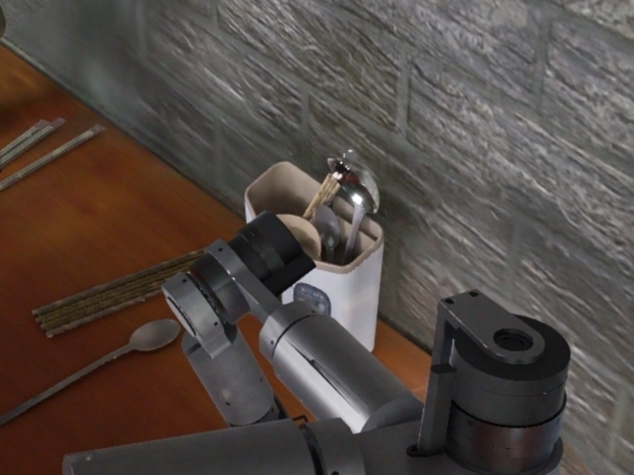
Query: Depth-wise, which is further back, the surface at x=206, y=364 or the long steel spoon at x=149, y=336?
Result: the long steel spoon at x=149, y=336
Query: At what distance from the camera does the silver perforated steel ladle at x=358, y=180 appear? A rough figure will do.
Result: roughly 1.4 m
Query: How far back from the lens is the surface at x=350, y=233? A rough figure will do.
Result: roughly 1.4 m
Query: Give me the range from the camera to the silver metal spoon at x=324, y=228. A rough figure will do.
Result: roughly 1.4 m
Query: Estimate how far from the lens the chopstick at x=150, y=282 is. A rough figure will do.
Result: roughly 1.5 m
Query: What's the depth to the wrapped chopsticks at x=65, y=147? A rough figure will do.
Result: roughly 1.8 m
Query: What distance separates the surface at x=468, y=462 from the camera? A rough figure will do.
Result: roughly 0.7 m
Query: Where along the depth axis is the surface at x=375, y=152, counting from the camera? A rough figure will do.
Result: roughly 1.4 m
